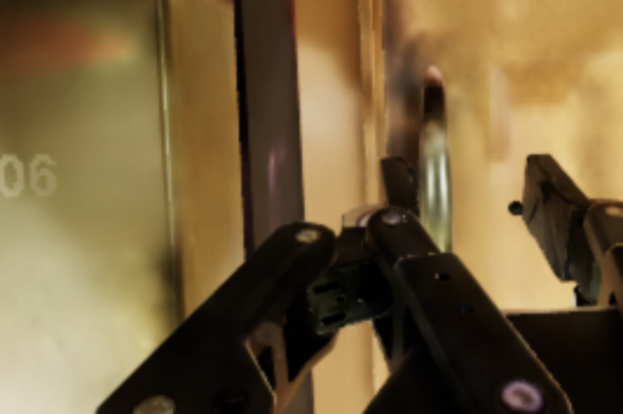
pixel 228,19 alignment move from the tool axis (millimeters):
left: 71 / up: 47
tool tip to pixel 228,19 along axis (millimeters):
20
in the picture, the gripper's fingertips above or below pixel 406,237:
above
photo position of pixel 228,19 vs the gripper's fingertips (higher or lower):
higher
